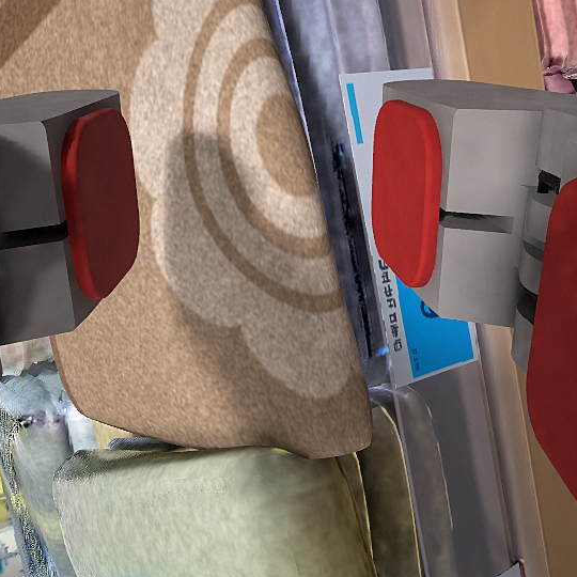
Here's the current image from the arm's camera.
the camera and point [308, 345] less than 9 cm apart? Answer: no
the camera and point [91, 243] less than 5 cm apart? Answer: no
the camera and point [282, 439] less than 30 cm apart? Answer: yes
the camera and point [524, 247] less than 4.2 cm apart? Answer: no
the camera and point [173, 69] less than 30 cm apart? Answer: yes
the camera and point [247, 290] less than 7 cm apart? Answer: no
